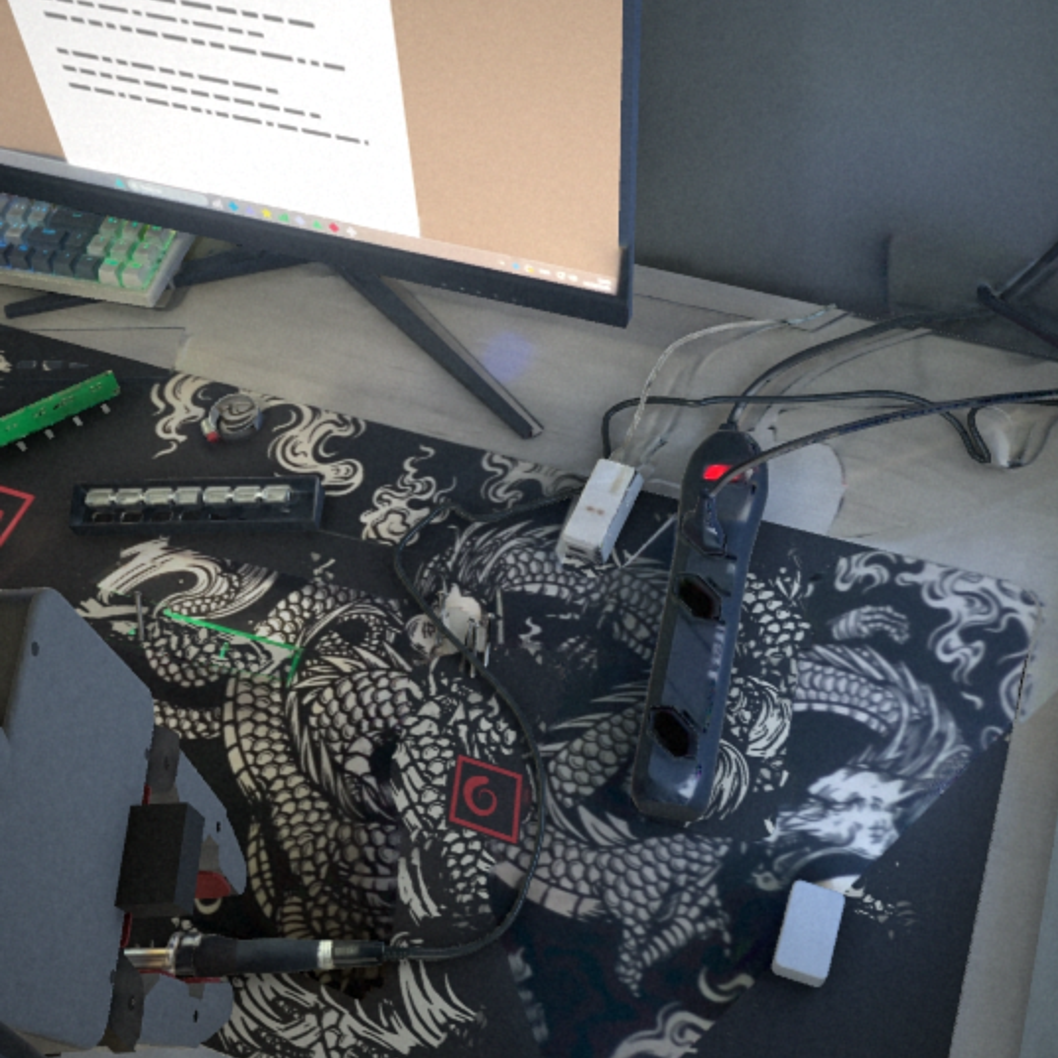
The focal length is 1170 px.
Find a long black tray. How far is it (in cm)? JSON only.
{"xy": [270, 495], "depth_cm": 77.1}
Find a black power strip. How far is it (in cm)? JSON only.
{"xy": [672, 710], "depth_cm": 64.9}
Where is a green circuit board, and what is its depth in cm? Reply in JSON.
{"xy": [91, 387], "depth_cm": 81.5}
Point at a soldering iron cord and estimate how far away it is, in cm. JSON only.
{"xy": [408, 584], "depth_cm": 73.2}
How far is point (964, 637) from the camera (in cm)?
71.0
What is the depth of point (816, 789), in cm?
66.6
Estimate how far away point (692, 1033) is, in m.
0.604
